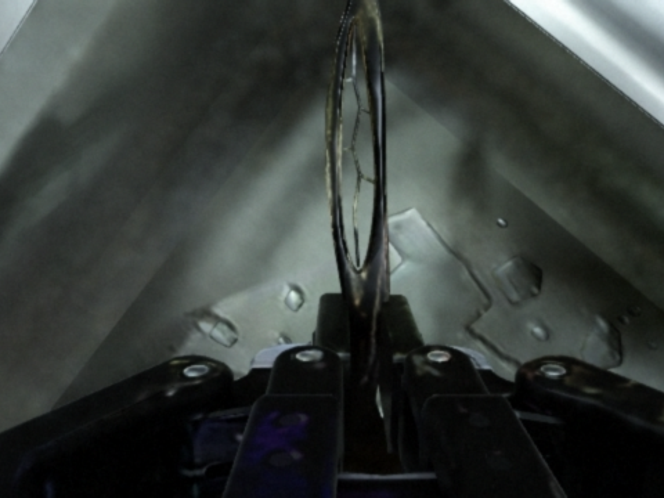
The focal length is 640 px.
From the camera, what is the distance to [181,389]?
0.327 ft

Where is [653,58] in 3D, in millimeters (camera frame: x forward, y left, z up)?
(117, -59, 35)

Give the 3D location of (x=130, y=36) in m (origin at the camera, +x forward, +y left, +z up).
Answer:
(0.191, 0.060, 0.063)

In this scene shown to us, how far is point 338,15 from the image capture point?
0.809 feet

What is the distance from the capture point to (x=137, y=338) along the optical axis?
0.288m

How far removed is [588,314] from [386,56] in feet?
0.413

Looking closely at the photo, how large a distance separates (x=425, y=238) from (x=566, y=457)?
156mm

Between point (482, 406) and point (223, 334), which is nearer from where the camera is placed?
point (482, 406)

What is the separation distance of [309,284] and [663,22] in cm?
17.8

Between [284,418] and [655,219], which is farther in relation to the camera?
[655,219]

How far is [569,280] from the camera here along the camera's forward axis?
0.801ft

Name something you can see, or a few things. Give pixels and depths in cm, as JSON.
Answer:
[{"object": "black utensil", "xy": [354, 291], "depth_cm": 14.7}]

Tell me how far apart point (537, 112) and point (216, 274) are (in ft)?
0.474

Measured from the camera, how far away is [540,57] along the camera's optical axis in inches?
6.27

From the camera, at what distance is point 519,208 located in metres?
0.245

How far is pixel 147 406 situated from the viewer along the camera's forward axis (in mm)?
95

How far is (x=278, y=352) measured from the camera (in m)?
0.127

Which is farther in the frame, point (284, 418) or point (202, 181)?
point (202, 181)
